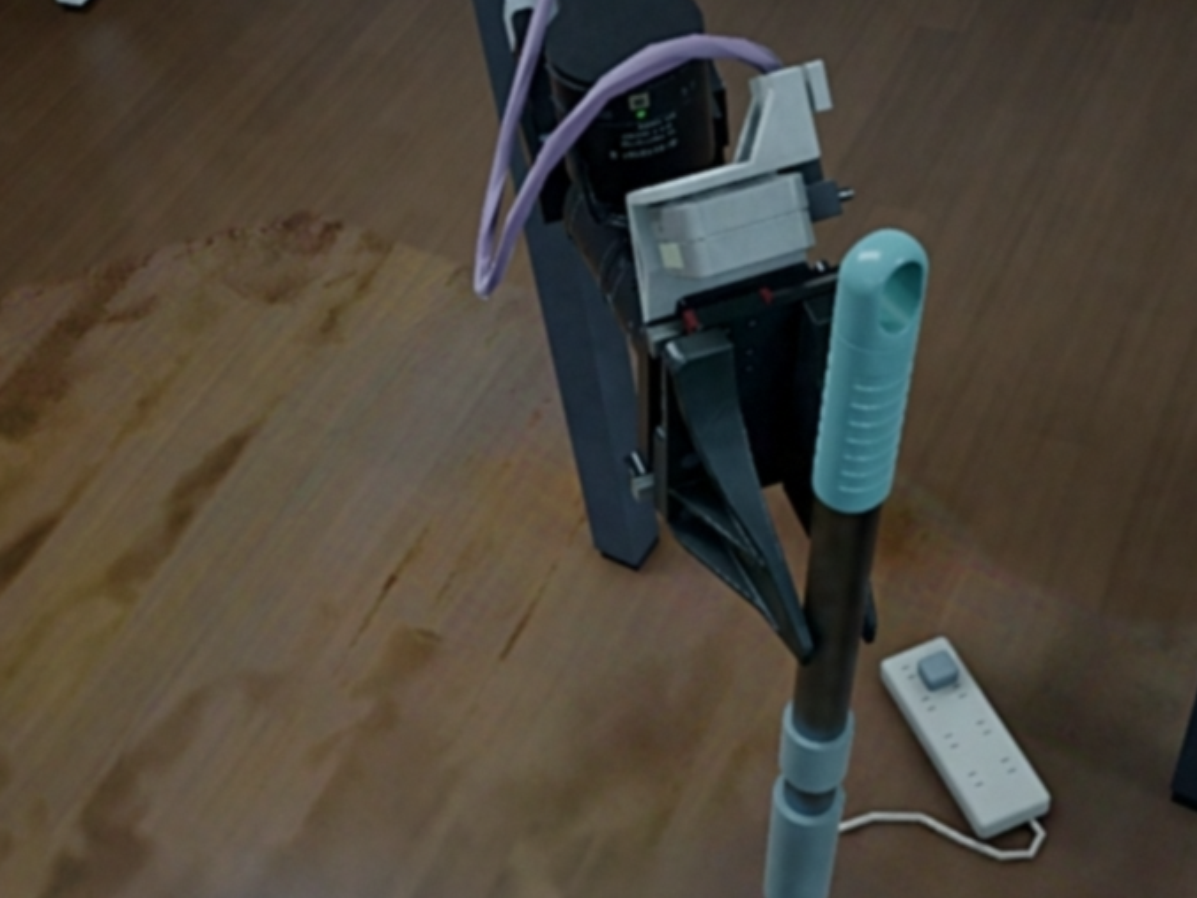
How wide do my fingers need to spread to hold the white power strip at [930, 672] (inches)? Roughly is fine.

3 in

Before I go further, how long is the white power strip at [930, 672] (inches)? Roughly is fine.

8 in

